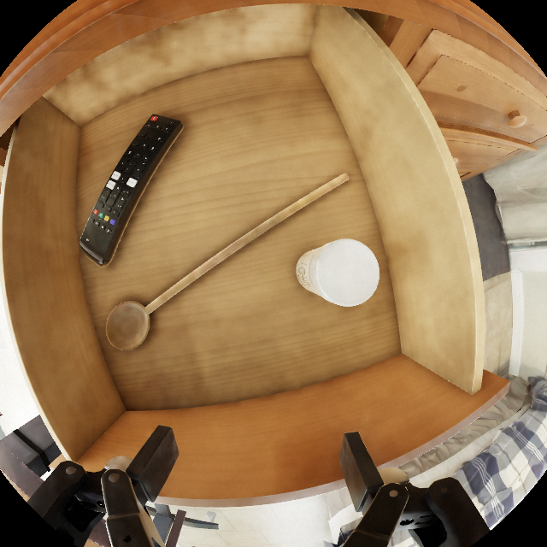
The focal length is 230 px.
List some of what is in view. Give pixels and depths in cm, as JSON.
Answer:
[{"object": "black remote control", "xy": [156, 142], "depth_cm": 18.1}, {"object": "wooden spoon", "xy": [125, 322], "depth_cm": 19.8}]

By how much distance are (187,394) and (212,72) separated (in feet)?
1.21

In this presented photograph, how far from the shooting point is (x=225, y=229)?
0.671ft

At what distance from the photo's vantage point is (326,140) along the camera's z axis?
0.21 m

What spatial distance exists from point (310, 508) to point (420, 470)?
68.5cm

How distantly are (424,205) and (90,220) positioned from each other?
29.1 centimetres

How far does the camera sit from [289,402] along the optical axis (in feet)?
0.61

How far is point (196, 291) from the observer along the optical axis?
0.670 feet

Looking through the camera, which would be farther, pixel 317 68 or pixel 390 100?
pixel 317 68

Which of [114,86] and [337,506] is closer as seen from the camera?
[114,86]

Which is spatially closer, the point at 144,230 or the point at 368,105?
the point at 368,105

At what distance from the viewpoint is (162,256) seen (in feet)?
0.67

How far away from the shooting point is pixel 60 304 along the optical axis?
15.6cm

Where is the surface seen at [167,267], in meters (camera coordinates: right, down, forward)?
(-0.099, -0.006, 0.203)

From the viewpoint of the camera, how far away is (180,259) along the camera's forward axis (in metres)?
0.20

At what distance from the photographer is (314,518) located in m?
0.84

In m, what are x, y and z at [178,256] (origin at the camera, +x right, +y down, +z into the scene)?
(-0.089, -0.015, 0.203)

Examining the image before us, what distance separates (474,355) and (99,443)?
0.32 meters
